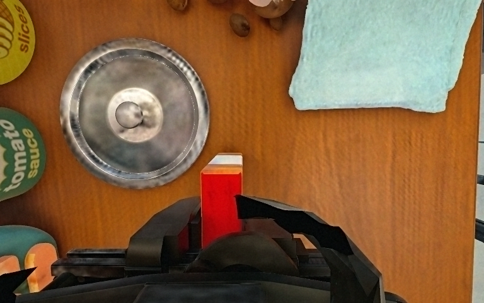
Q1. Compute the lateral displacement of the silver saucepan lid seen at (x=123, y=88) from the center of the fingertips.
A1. 0.071 meters left

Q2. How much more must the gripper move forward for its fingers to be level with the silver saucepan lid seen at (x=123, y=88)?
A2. about 0.047 meters

